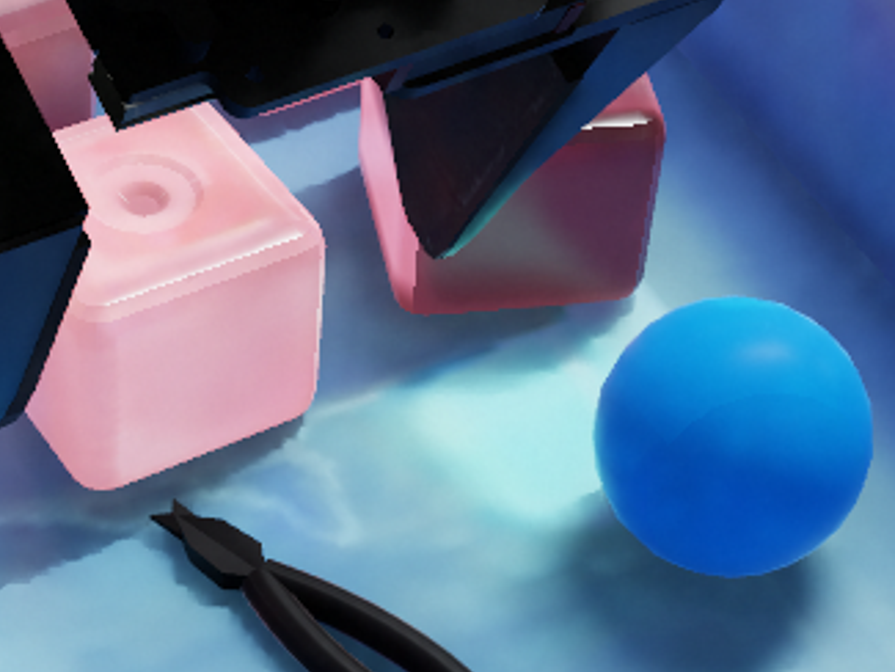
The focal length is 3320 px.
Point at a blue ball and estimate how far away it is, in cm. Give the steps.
Location: (728, 417)
Endpoints: (670, 561), (795, 311)
Size in the image = √((795 − 670)² + (561 − 311)²) = 280 px
Real size ≈ 5.6 cm
Distance = focal length × real size / size in the image = 3320 × 5.6 / 280 = 66.4 cm
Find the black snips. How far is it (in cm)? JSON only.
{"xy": [246, 568], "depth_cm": 66.7}
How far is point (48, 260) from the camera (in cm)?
44.8
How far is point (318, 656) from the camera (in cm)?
65.0
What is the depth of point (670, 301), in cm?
74.1
